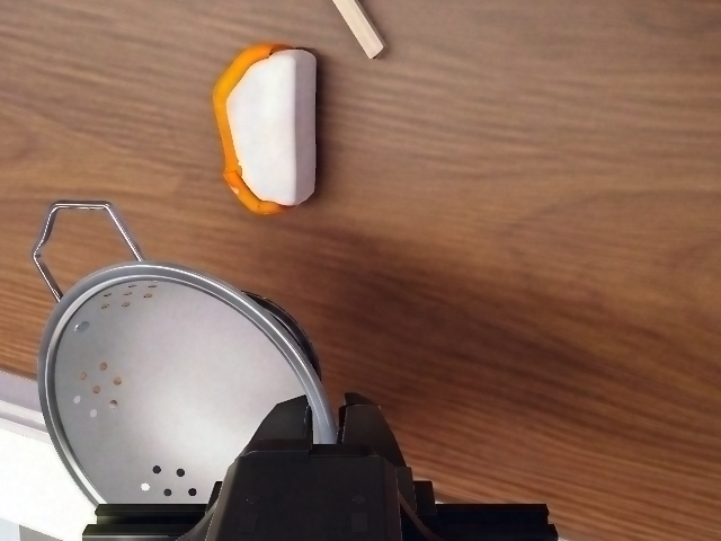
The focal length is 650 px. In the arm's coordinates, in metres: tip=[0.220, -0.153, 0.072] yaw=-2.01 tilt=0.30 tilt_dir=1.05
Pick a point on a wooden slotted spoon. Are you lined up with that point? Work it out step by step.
Wooden slotted spoon: pixel (358, 18)
Spot straight below the gripper: (397, 325)
Error right in the image ≈ -0.013 m
Error up in the image ≈ 0.112 m
Image right, in the arm's axes = (cos(yaw), sin(yaw)) = (cos(-2.01), sin(-2.01)) = (-0.425, -0.905)
Image up, in the arm's axes = (-sin(yaw), cos(yaw)) = (0.905, -0.425)
Move = error right × image right + error up × image up = -0.013 × (-0.425, -0.905) + 0.112 × (0.905, -0.425) = (0.107, -0.036) m
Goal = tip + move = (0.220, -0.153) + (0.107, -0.036) = (0.327, -0.189) m
Distance to move = √(0.107² + (-0.036)²) = 0.113 m
Lined up (within 0.02 m)? 0.113 ≥ 0.02, so no
